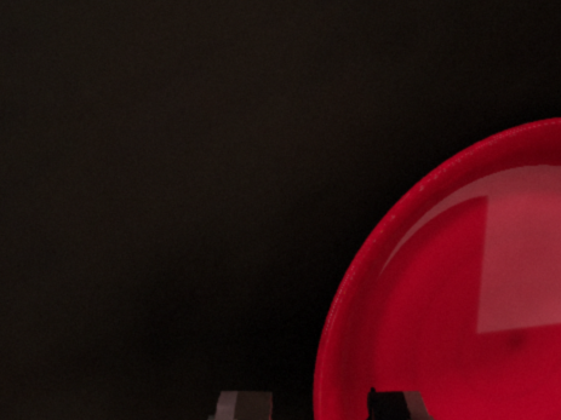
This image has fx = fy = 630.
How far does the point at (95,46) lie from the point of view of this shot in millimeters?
192mm
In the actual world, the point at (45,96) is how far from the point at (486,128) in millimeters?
152mm
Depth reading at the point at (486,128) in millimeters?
231mm
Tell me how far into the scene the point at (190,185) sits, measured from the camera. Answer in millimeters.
208mm
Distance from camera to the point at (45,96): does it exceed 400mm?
No
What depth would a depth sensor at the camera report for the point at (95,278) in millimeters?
208mm
